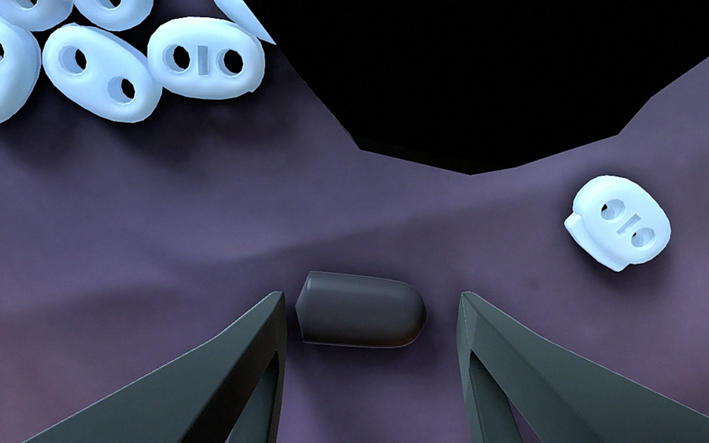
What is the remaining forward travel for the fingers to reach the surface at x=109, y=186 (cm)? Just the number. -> 0.5
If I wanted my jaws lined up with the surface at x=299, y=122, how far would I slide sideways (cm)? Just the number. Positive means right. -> -1.6
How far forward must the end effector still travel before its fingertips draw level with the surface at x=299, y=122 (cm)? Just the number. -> 0.8
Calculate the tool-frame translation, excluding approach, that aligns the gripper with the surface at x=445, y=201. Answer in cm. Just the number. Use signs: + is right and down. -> [1.6, -2.7]
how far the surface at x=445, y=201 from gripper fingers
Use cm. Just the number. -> 3.2
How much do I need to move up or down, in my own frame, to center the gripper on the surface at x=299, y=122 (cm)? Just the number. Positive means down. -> -4.5
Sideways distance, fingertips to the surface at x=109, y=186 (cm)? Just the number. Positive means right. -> -5.9
